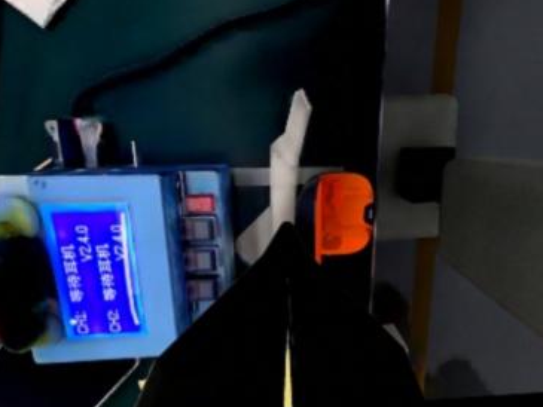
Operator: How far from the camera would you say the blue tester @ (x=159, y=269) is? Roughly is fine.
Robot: 0.14 m.
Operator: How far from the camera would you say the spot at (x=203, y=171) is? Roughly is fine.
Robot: 0.14 m.
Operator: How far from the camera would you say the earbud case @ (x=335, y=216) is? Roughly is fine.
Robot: 0.16 m.
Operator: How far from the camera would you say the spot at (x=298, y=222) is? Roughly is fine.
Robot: 0.11 m.
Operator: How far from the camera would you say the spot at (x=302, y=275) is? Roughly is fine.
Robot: 0.07 m.
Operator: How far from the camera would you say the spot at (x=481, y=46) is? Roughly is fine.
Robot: 0.74 m.
